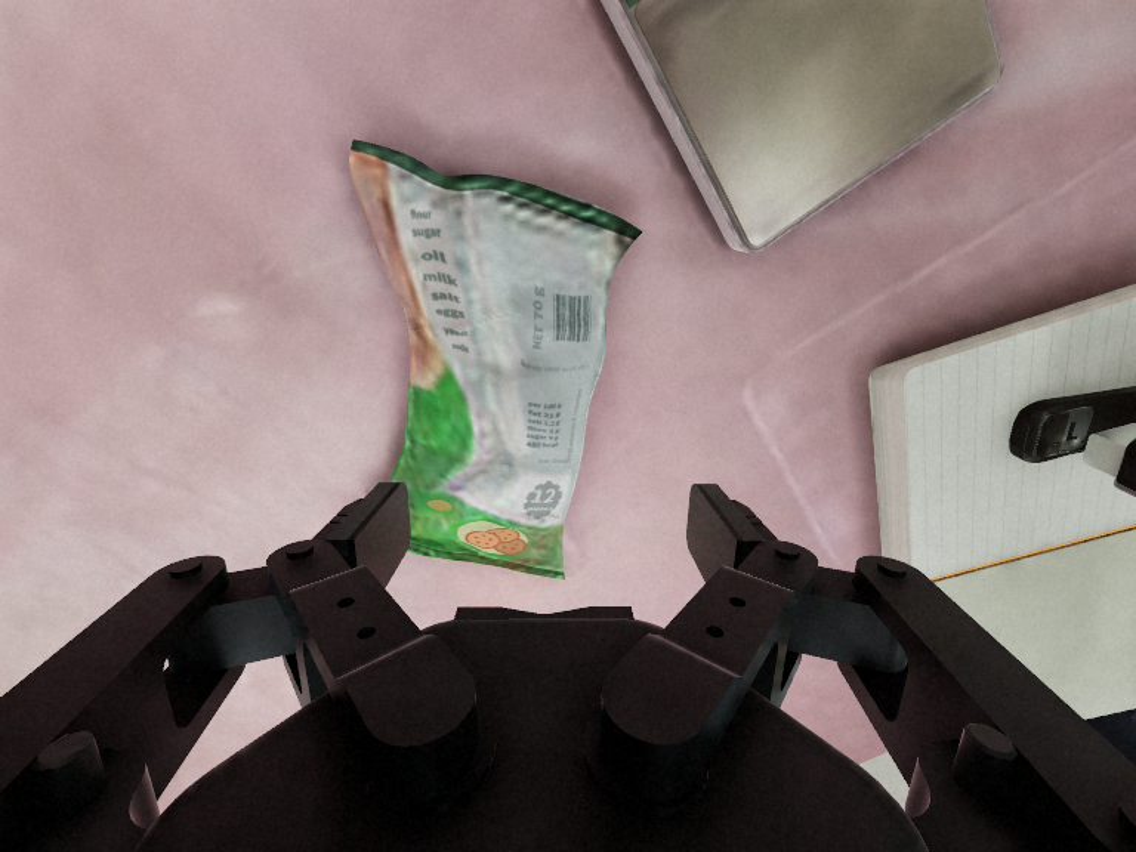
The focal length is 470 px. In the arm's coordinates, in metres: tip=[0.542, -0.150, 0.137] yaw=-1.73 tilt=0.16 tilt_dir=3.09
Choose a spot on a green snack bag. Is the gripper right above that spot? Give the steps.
Green snack bag: pixel (475, 289)
Going straight down, the gripper lands at: (549, 423)
Gap right in the picture ≈ -0.030 m
Gap up in the picture ≈ 0.055 m
Picture right, in the arm's axes = (cos(yaw), sin(yaw)) = (cos(-1.73), sin(-1.73)) = (-0.159, -0.987)
Picture up, in the arm's axes = (-sin(yaw), cos(yaw)) = (0.987, -0.159)
Move = gap right · picture right + gap up · picture up = -0.030 · (-0.159, -0.987) + 0.055 · (0.987, -0.159) = (0.059, 0.021) m
New position = tip + move = (0.542, -0.150) + (0.059, 0.021) = (0.601, -0.129) m
Distance to move = √(0.059² + 0.021²) = 0.063 m
Lined up (within 0.02 m)? 0.063 ≥ 0.02, so no
